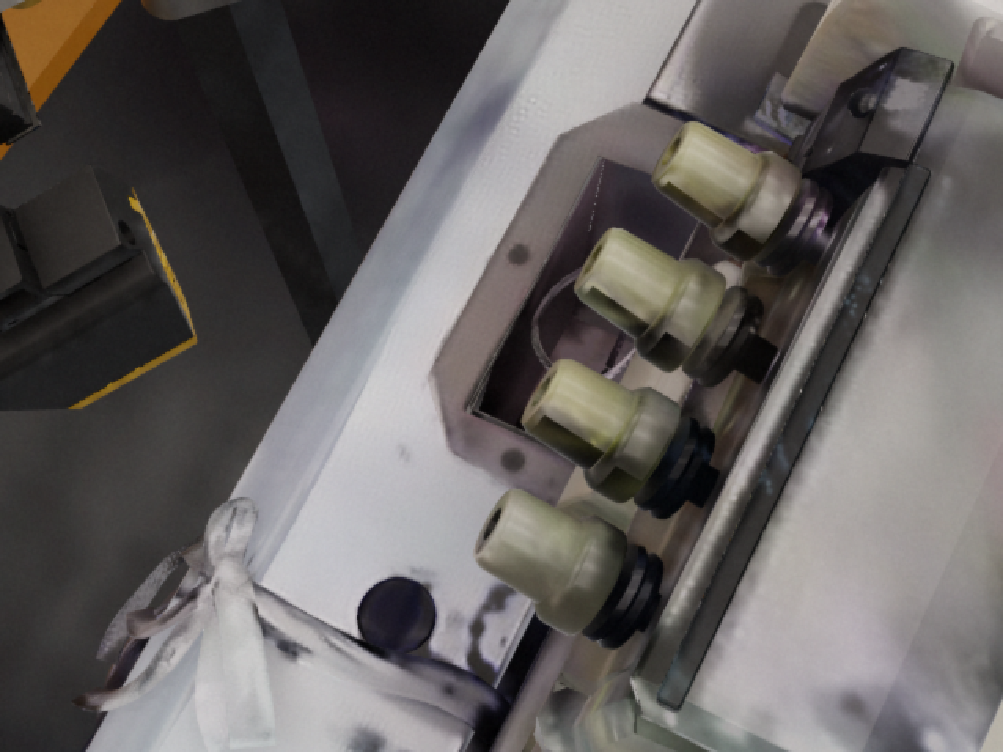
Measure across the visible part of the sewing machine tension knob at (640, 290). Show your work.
Real span ≈ 3.5 cm
Edge pixels: (586, 258), (706, 330)
Apparent span = √((706 - 586)² + (330 - 258)²) = 140 px
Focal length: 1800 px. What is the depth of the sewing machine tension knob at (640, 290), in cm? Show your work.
Distance = focal length · real span / apparent span = 1800 · 3.5 / 140 = 45.0 cm
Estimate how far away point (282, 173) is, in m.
1.13
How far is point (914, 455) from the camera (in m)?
0.39
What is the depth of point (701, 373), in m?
0.42
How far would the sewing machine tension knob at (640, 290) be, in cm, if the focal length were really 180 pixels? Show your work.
Distance = focal length · real span / apparent span = 180 · 3.5 / 140 = 4.5 cm
